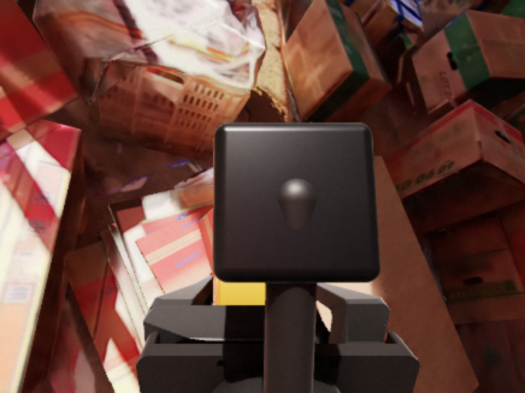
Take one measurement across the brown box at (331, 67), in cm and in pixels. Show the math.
Actual size: about 49.1 cm
Endpoints: (305, 13), (356, 119)
Apparent size = sqrt((356 - 305)^2 + (119 - 13)^2) = 118 px
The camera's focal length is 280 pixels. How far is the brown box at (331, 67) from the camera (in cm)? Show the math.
Depth = focal length * actual size / apparent size = 280 * 49.1 / 118 = 116.5 cm
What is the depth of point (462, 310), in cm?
115.5
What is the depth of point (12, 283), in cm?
38.4
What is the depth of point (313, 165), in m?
0.070
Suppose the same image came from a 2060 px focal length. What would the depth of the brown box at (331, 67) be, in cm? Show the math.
Depth = focal length * actual size / apparent size = 2060 * 49.1 / 118 = 857.2 cm
